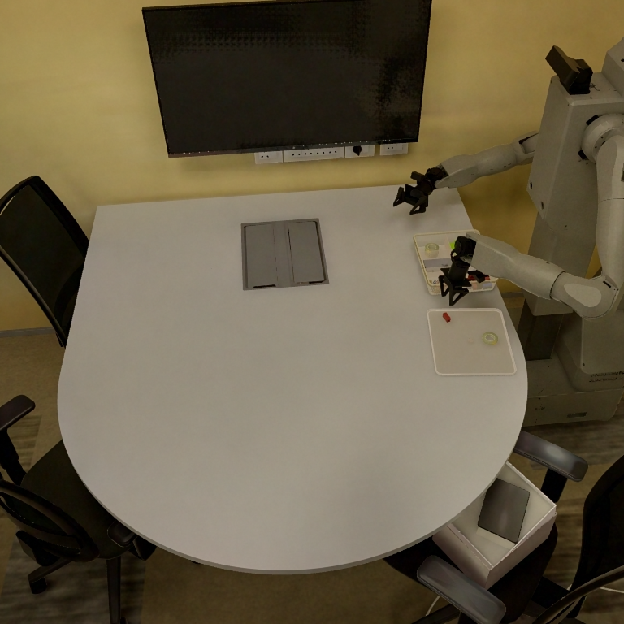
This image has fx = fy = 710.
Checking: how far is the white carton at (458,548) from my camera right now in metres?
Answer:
Approx. 2.04 metres.
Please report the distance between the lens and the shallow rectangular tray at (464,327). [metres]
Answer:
Approx. 2.41 metres.
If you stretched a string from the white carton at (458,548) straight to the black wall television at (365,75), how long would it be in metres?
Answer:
Approx. 1.63 metres.
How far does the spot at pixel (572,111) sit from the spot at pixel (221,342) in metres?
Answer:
Approx. 1.30 metres.
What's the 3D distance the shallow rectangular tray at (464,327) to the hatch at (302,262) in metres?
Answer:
Approx. 0.65 metres.
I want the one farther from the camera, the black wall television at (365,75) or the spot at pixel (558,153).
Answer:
The black wall television at (365,75).
